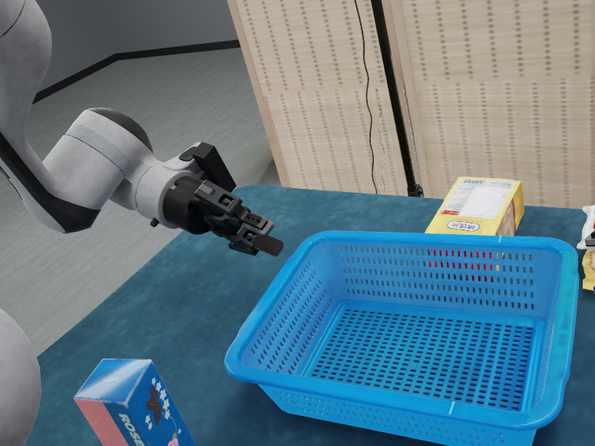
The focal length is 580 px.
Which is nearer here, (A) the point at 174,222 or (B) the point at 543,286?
(B) the point at 543,286

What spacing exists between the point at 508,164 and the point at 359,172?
47.7 centimetres

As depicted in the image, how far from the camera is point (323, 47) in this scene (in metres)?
1.64

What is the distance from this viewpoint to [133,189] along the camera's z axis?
2.725 ft

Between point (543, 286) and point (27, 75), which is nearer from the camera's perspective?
point (27, 75)

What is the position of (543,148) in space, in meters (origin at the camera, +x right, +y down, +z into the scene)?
(0.626, -0.190, 1.450)

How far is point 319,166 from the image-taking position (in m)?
1.91

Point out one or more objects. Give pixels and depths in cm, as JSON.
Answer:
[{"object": "blue basket", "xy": [546, 349], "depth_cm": 62.1}, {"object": "lamp stand", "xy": [392, 88], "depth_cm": 128.1}]

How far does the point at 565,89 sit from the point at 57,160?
44.45 inches

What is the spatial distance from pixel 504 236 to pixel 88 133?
54.8cm

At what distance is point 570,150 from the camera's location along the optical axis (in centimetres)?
141.2

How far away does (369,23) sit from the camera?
152.1cm

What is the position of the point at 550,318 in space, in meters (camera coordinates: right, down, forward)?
(0.291, 0.111, 0.658)

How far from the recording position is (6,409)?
0.30 m

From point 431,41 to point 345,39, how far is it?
25.4 cm

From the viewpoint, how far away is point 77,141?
30.24 inches

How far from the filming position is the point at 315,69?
1702 millimetres

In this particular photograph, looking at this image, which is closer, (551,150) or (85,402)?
(85,402)
